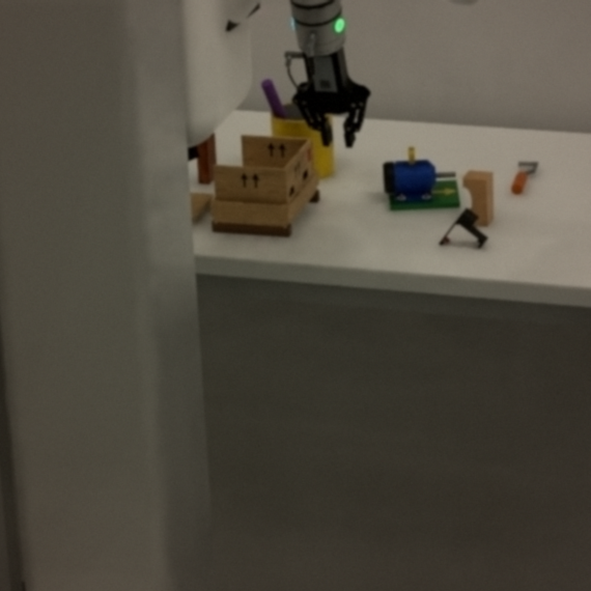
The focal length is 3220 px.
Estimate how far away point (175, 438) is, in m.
3.378
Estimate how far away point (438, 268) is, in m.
3.676
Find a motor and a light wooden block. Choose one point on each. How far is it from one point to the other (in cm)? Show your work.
Motor: pixel (414, 173), depth ≈ 385.3 cm
Light wooden block: pixel (483, 196), depth ≈ 376.9 cm
Difference in the image plane ≈ 8.1 cm
Depth difference = 385.3 - 376.9 = 8.4 cm
Distance = sqrt(difference in the image plane^2 + depth difference^2) = sqrt(8.1^2 + 8.4^2) = 11.7 cm
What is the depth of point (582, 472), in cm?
425.5
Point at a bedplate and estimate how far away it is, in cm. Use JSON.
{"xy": [446, 189], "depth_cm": 388.5}
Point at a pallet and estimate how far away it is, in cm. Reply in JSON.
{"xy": [237, 217], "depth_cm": 380.0}
